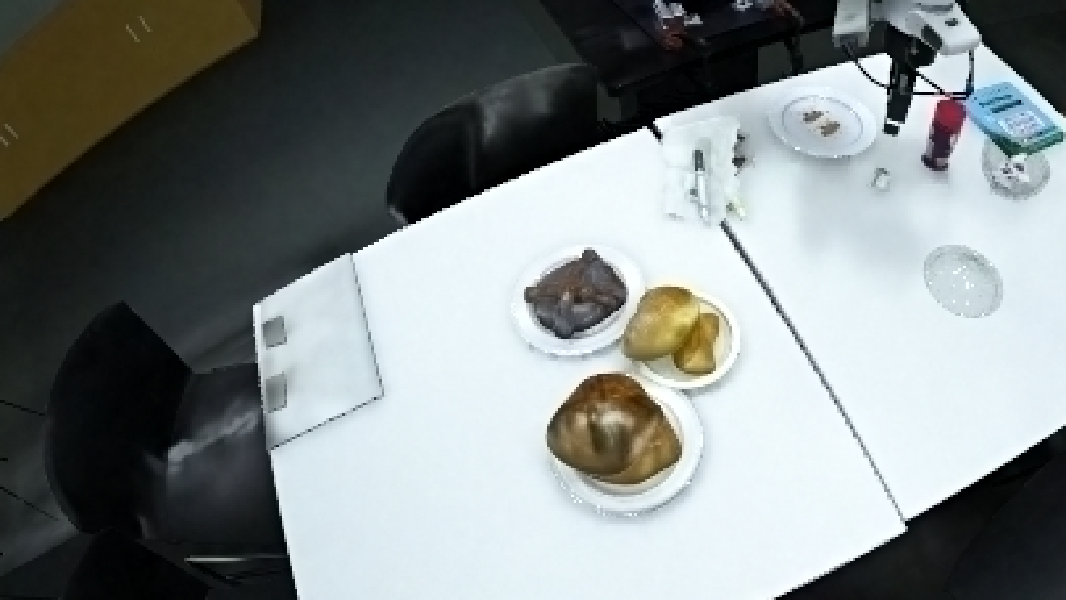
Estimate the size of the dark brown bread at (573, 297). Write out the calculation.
True size ≈ 12.6 cm
Edge pixels: (537, 321), (615, 272)
Size in the image = √((615 − 537)² + (321 − 272)²) = 92 px
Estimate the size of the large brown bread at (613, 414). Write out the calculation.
True size ≈ 12.6 cm
Edge pixels: (568, 467), (641, 384)
Size in the image = √((641 − 568)² + (467 − 384)²) = 111 px
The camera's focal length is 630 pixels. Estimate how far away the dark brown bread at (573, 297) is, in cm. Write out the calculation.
Depth = focal length × true size / size in the image = 630 × 12.6 / 92 = 86.3 cm
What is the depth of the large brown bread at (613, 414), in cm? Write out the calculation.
Depth = focal length × true size / size in the image = 630 × 12.6 / 111 = 71.5 cm
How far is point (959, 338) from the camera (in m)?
0.744
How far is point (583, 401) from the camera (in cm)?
69.8
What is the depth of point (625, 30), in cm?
114.3
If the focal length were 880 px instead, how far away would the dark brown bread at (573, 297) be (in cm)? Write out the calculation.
Depth = focal length × true size / size in the image = 880 × 12.6 / 92 = 120.5 cm
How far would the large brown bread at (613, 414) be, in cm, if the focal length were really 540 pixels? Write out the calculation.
Depth = focal length × true size / size in the image = 540 × 12.6 / 111 = 61.3 cm
